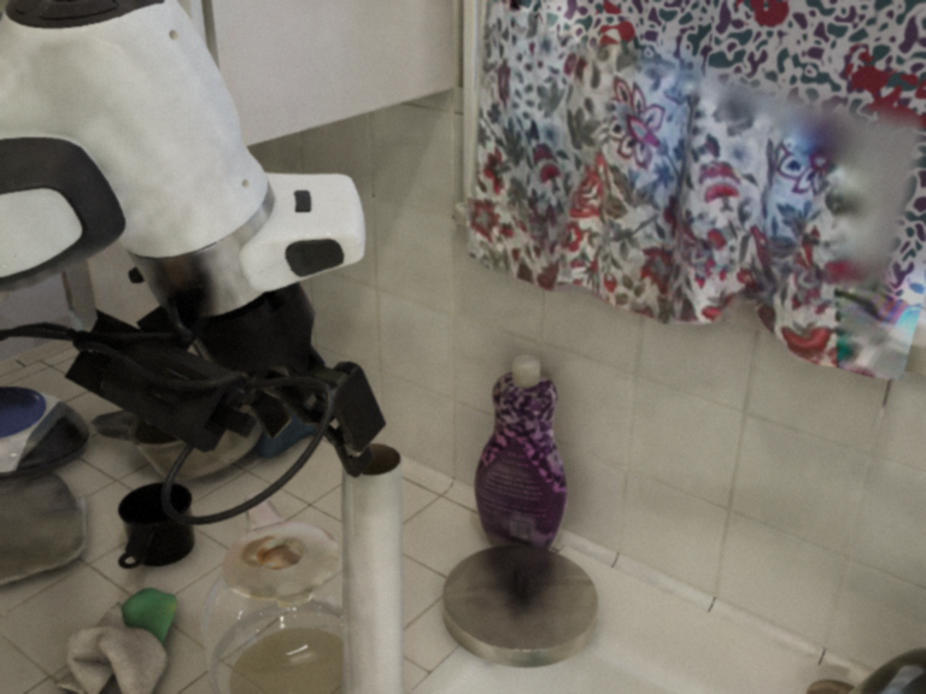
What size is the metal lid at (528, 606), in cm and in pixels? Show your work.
True size ≈ 15.5 cm
Edge pixels: (442, 606), (597, 606)
Size in pixels = 597 − 442 = 155 px
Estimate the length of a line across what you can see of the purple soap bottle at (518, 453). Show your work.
True size ≈ 8.3 cm
Edge pixels: (481, 453), (559, 453)
Size in pixels = 559 − 481 = 78 px
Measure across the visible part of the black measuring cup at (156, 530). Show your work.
True size ≈ 9.3 cm
Edge pixels: (156, 483), (156, 566)
Size in pixels = 566 − 483 = 83 px
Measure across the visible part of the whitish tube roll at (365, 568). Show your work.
True size ≈ 5.0 cm
Edge pixels: (342, 569), (403, 568)
Size in pixels = √((403 − 342)² + (569 − 568)²) = 61 px
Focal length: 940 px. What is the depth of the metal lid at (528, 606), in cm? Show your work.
Distance = focal length × true size / size in pixels = 940 × 15.5 / 155 = 94.0 cm
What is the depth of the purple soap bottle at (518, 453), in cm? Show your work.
Distance = focal length × true size / size in pixels = 940 × 8.3 / 78 = 100.0 cm
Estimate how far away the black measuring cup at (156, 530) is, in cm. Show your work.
Distance = focal length × true size / size in pixels = 940 × 9.3 / 83 = 105.3 cm
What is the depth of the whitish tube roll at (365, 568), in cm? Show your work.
Distance = focal length × true size / size in pixels = 940 × 5.0 / 61 = 77.0 cm
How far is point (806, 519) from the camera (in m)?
0.867
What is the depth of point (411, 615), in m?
0.960
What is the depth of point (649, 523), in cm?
98.5
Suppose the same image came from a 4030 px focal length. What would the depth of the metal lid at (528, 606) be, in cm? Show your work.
Distance = focal length × true size / size in pixels = 4030 × 15.5 / 155 = 403.0 cm
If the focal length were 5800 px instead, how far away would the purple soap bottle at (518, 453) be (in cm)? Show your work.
Distance = focal length × true size / size in pixels = 5800 × 8.3 / 78 = 617.2 cm
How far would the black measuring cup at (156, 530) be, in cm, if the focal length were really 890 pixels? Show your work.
Distance = focal length × true size / size in pixels = 890 × 9.3 / 83 = 99.7 cm
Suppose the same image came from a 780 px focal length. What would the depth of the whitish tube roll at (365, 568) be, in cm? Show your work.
Distance = focal length × true size / size in pixels = 780 × 5.0 / 61 = 63.9 cm
